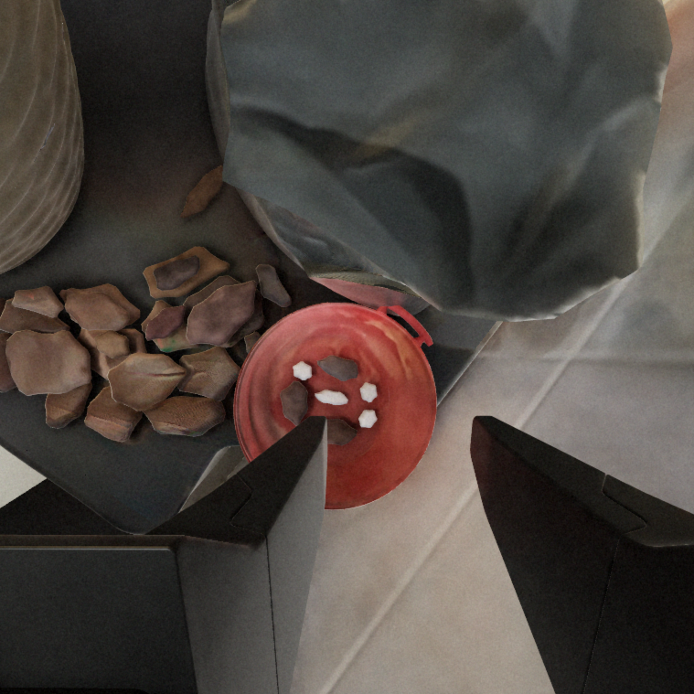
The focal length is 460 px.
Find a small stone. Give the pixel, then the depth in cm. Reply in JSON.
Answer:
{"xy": [345, 372], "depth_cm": 34.9}

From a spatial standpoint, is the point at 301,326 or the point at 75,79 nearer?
the point at 75,79

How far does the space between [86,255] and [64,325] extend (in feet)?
0.171

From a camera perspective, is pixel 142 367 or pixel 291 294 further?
pixel 291 294

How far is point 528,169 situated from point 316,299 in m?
0.210

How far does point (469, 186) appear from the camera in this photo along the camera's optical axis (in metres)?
0.163

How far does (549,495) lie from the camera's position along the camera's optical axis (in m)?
0.073

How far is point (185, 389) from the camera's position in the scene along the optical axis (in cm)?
32.1

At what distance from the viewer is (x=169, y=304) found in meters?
0.333

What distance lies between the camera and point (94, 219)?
0.323 metres

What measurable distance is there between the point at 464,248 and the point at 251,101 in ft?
0.296

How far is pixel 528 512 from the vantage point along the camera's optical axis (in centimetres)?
8.0

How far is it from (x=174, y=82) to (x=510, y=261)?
293 millimetres

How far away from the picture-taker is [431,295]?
0.188 m

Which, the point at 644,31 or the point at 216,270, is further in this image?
the point at 216,270

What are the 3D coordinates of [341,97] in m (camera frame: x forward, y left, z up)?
(0.157, 0.002, 0.085)

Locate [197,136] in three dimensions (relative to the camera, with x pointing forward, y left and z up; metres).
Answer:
(0.340, 0.110, 0.154)

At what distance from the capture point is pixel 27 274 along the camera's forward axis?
31.3cm
